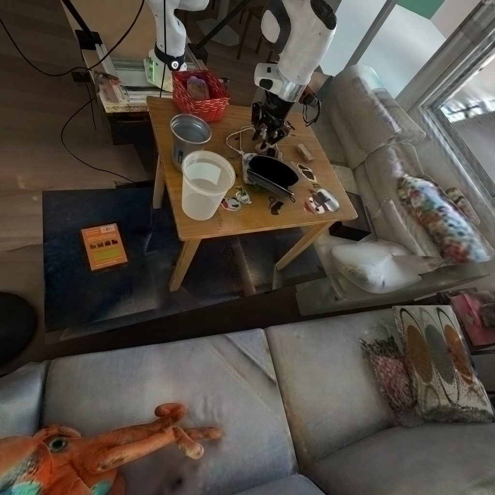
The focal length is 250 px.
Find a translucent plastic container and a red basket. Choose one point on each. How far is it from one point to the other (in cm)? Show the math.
Translucent plastic container: pixel (210, 169), depth ≈ 61.6 cm
Red basket: pixel (186, 104), depth ≈ 75.6 cm
Offset in the image plane ≈ 25.5 cm
Depth offset = 75.6 − 61.6 = 14.0 cm
Distance = √(offset in the image plane² + depth offset²) = √(25.5² + 14.0²) = 29.1 cm
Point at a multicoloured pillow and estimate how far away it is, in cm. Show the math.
Location: (436, 218)
Opposite edges: (405, 176), (474, 262)
Size in pixels = √((474 − 405)² + (262 − 176)²) = 110 px
True size ≈ 66.3 cm
Distance = focal length × true size ÷ size in pixels = 250 × 66.3 ÷ 110 = 150.7 cm
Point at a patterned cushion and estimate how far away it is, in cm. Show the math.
Location: (430, 366)
Opposite edges: (409, 375), (471, 355)
Size in pixels = √((471 − 409)² + (375 − 355)²) = 65 px
True size ≈ 28.7 cm
Distance = focal length × true size ÷ size in pixels = 250 × 28.7 ÷ 65 = 110.4 cm
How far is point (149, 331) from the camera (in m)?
1.34
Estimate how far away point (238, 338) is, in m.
1.13
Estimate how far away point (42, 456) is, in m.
0.55
